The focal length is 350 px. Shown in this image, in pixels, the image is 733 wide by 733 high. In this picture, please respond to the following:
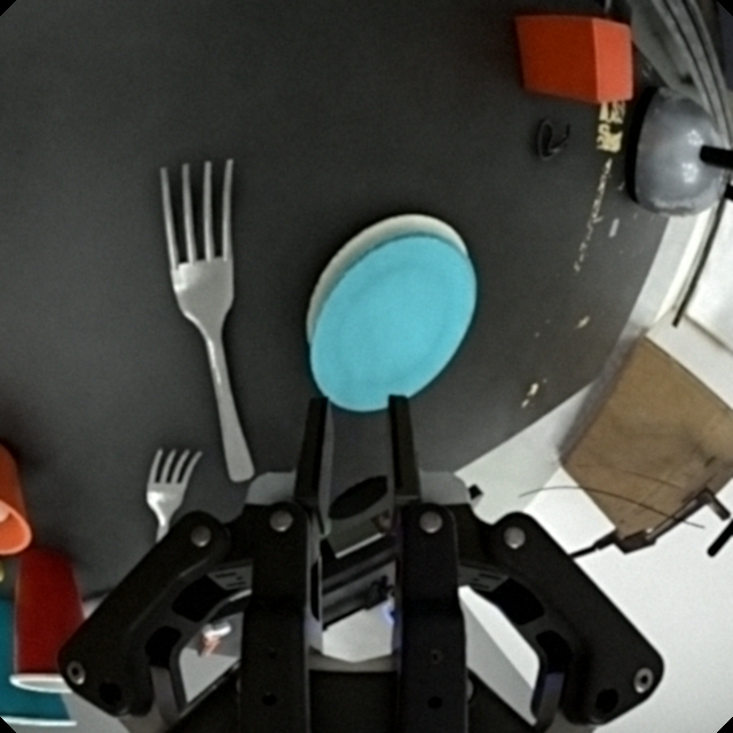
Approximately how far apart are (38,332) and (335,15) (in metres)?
0.166

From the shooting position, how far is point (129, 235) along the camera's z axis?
0.325ft

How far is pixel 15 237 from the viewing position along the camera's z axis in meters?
0.072

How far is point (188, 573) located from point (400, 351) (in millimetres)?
153

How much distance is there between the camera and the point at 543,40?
0.100m

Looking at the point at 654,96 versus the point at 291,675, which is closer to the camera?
the point at 291,675

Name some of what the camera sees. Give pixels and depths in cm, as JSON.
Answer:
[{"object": "white plate", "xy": [347, 254], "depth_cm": 14.4}, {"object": "red block", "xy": [578, 60], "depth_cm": 9.5}, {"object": "fork", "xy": [213, 294], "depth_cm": 12.8}, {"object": "small black clip", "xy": [538, 135], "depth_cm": 15.7}, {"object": "blue plate", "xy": [384, 307], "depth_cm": 16.7}]

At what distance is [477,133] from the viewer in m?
0.143

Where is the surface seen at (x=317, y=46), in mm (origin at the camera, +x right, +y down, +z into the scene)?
(-18, -116, 88)

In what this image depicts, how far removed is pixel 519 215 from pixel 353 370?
0.144 m

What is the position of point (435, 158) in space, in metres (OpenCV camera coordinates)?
(0.033, -0.098, 0.143)

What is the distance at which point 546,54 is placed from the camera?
0.106 metres

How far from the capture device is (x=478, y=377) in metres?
0.291

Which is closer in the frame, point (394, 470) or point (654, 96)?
point (394, 470)

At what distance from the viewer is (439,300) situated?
185 millimetres

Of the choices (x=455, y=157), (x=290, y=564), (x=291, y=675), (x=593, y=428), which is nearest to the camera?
(x=291, y=675)

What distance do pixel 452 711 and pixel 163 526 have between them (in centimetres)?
21.3

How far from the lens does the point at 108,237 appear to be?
0.095 metres
